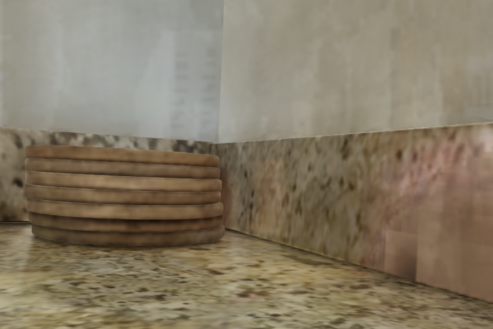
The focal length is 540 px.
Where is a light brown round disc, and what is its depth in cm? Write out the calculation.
Pixel: (73, 178)
Edge pixels: (25, 178), (221, 187)
Apparent span = √((221 - 25)² + (187 - 178)²) = 196 px
True span ≈ 17.0 cm
Distance = focal length × true span / apparent span = 540 × 17.0 / 196 = 46.8 cm
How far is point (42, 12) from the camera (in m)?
0.597
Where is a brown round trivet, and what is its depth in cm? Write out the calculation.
Pixel: (152, 238)
Edge pixels: (33, 234), (224, 235)
Apparent span = √((224 - 33)² + (235 - 234)²) = 191 px
True span ≈ 16.8 cm
Distance = focal length × true span / apparent span = 540 × 16.8 / 191 = 47.5 cm
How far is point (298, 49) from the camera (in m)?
0.527
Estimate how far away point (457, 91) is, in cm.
34.8
